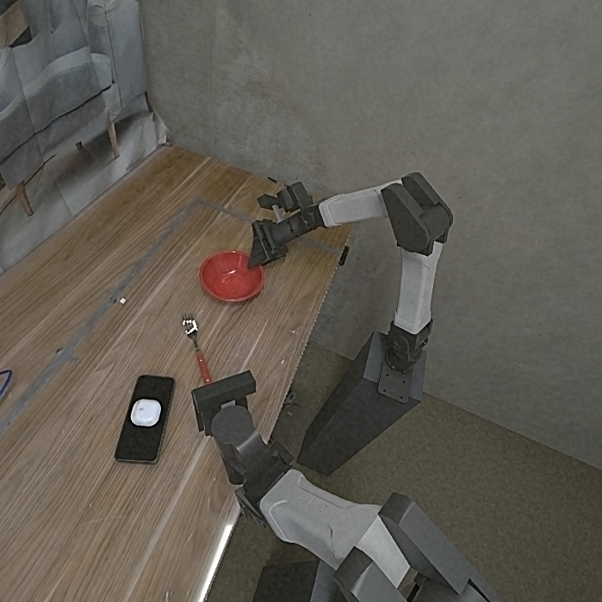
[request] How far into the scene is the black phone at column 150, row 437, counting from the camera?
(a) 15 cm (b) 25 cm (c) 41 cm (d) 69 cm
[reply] d
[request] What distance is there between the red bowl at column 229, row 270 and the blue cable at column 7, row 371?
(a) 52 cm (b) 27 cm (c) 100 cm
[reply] a
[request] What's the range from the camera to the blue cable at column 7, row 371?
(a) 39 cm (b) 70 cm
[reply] b
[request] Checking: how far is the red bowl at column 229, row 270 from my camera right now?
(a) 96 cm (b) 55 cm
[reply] a
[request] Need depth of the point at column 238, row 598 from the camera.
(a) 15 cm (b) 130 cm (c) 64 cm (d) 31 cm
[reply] b
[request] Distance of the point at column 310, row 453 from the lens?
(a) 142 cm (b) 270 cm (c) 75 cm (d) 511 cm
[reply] a
